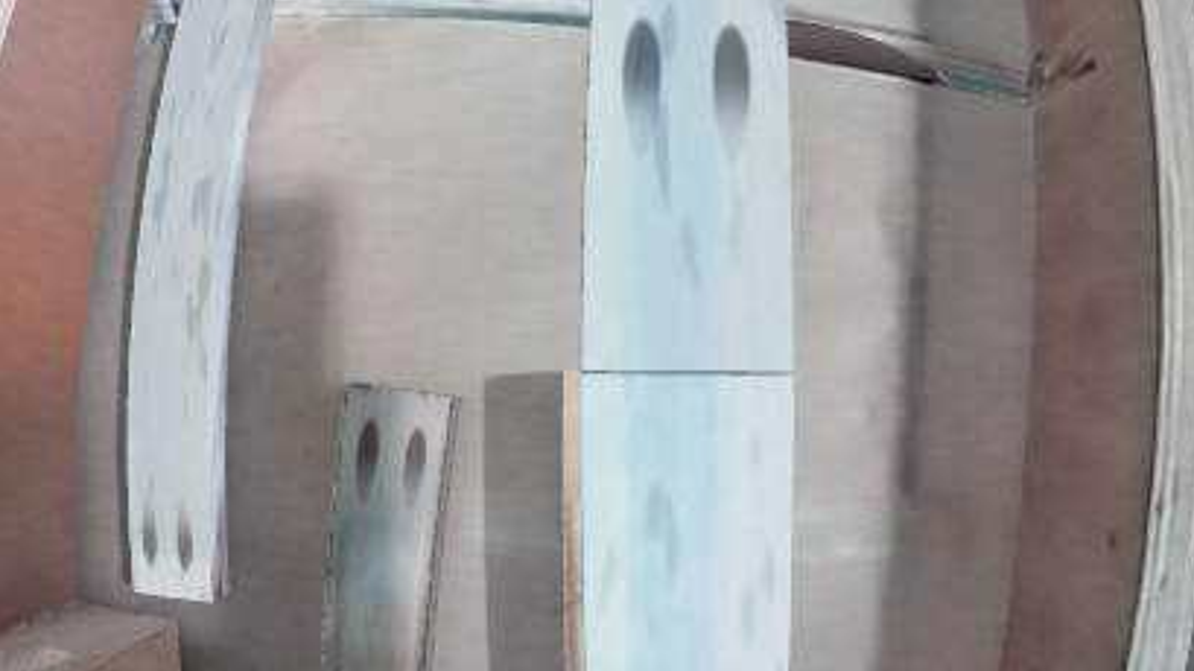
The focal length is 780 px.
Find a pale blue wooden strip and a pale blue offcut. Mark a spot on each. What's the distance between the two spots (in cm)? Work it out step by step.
Pale blue wooden strip: at (667, 567), depth ≈ 15.3 cm
Pale blue offcut: at (693, 229), depth ≈ 15.5 cm
Offset in the image plane ≈ 6.8 cm
Depth offset = 15.5 - 15.3 = 0.2 cm
Distance = √(offset in the image plane² + depth offset²) = √(6.8² + 0.2²) = 6.8 cm
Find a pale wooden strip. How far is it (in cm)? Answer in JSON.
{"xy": [220, 42], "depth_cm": 28.8}
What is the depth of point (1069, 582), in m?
0.31
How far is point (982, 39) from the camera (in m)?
0.37
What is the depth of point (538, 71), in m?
0.33
